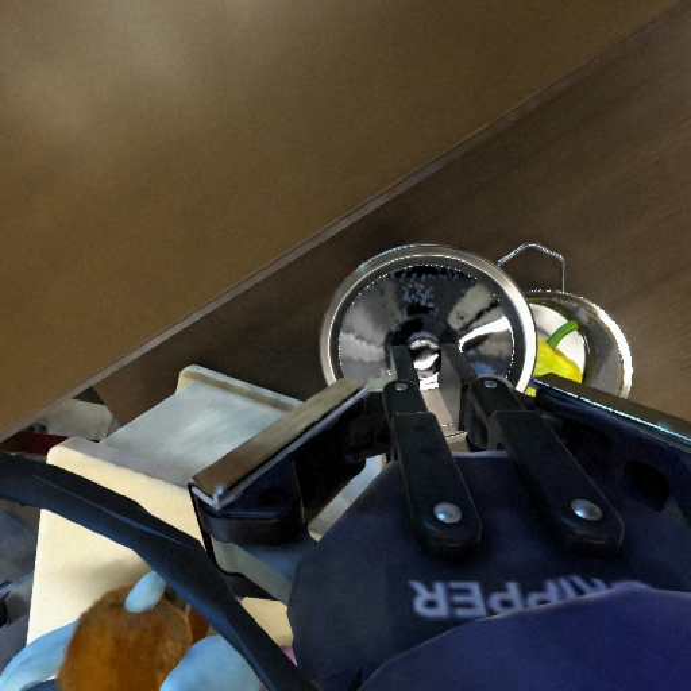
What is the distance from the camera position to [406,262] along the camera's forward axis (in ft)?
0.531

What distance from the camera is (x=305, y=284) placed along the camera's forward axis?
9.38 inches

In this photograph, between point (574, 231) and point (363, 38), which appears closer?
point (363, 38)

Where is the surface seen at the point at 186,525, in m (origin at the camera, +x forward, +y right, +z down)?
(0.151, -0.064, 0.073)

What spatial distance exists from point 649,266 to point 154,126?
0.830 feet

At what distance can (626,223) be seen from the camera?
21.0 centimetres

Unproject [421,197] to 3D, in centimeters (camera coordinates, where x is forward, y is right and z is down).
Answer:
(21.9, 4.5, -8.7)

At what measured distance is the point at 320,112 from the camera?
3.89 inches

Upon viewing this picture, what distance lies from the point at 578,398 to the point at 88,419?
4.258 ft

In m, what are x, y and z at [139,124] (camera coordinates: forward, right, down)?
(0.105, -0.058, -0.062)

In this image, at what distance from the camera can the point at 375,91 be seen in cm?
9.6

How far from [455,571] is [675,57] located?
27.2 centimetres

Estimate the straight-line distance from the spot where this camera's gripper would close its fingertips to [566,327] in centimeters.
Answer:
9.0

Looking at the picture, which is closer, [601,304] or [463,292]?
[463,292]

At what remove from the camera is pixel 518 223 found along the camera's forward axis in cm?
21.6

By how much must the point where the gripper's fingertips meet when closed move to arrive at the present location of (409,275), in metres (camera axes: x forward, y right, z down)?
(-0.004, -0.006, -0.039)

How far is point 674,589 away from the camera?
60 mm

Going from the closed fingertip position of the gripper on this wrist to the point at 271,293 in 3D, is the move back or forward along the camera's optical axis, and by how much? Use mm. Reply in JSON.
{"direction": "forward", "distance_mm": 74}

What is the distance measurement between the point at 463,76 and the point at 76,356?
14.1 centimetres

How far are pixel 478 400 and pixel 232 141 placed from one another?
104 millimetres

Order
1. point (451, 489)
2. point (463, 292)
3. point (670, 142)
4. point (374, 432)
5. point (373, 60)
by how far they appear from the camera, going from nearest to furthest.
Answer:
point (451, 489) < point (373, 60) < point (374, 432) < point (463, 292) < point (670, 142)

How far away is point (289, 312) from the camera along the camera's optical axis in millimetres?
243

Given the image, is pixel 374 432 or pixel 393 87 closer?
pixel 393 87

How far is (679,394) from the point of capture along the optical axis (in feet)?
0.743

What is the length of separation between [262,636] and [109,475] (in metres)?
0.148

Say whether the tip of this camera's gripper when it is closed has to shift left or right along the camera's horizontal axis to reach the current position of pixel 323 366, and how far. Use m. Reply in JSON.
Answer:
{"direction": "left", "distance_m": 0.045}

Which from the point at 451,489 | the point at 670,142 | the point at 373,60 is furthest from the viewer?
the point at 670,142
